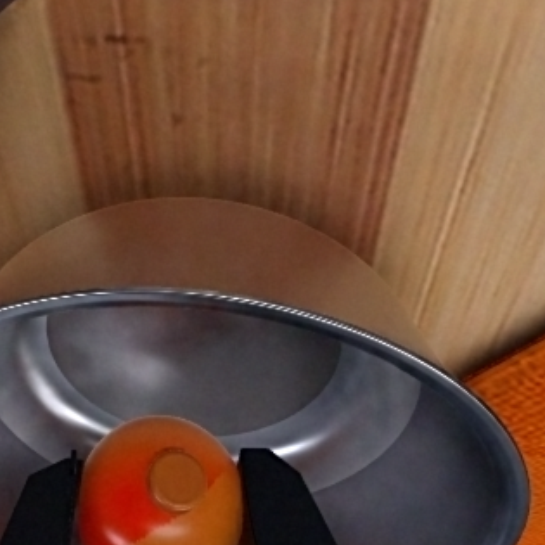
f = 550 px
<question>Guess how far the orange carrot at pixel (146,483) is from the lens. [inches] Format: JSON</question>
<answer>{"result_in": 3.6}</answer>
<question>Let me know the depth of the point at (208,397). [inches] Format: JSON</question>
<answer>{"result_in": 6.0}</answer>
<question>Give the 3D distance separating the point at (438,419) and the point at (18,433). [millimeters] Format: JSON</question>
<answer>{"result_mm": 103}</answer>
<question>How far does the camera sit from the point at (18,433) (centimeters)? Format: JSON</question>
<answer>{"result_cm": 13.7}</answer>
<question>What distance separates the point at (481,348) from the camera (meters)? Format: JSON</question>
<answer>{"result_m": 0.145}</answer>
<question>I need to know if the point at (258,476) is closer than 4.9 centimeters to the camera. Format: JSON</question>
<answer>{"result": false}</answer>
